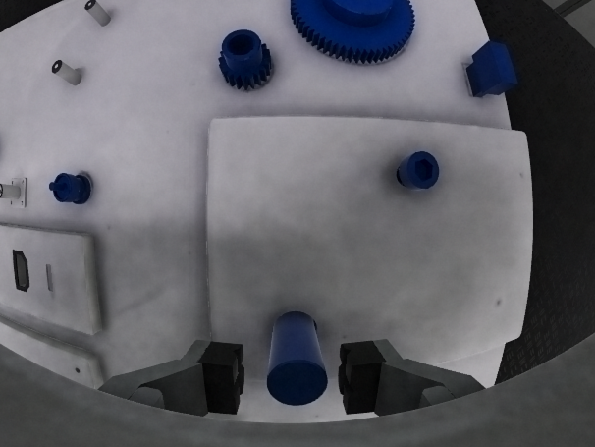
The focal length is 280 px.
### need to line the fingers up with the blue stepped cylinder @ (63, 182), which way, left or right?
Pretty sure it's left.

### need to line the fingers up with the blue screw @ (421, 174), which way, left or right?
Pretty sure it's right.

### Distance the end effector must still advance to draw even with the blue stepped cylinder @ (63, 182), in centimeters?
About 1.5 cm, forward only.

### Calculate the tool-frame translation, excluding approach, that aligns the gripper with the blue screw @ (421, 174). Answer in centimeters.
The gripper should go 4.6 cm to the right and 6.2 cm up.

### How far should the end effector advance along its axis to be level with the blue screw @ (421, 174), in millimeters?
7 mm more.

